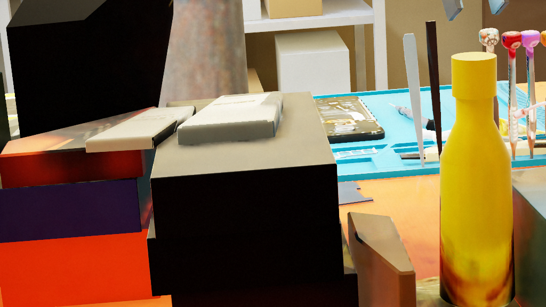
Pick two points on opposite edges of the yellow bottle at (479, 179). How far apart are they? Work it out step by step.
Real size ≈ 4.2 cm
Opposite edges: (440, 179), (511, 179)
Size in the image = 511 - 440 = 71 px
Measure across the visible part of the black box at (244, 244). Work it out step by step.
Real size ≈ 11.2 cm
Opposite edges: (147, 253), (341, 237)
Size in the image = √((341 - 147)² + (253 - 237)²) = 195 px
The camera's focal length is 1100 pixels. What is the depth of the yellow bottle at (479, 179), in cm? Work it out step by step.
Distance from the camera = focal length · real size / size in the image = 1100 · 4.2 / 71 = 65.1 cm
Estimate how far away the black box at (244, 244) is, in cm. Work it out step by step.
Distance from the camera = focal length · real size / size in the image = 1100 · 11.2 / 195 = 63.2 cm
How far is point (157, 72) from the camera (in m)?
0.80
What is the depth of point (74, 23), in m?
0.74
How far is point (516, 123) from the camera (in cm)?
93.0
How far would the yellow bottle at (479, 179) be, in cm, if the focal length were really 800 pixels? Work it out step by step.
Distance from the camera = focal length · real size / size in the image = 800 · 4.2 / 71 = 47.3 cm
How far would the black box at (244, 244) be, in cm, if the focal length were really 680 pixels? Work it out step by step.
Distance from the camera = focal length · real size / size in the image = 680 · 11.2 / 195 = 39.1 cm
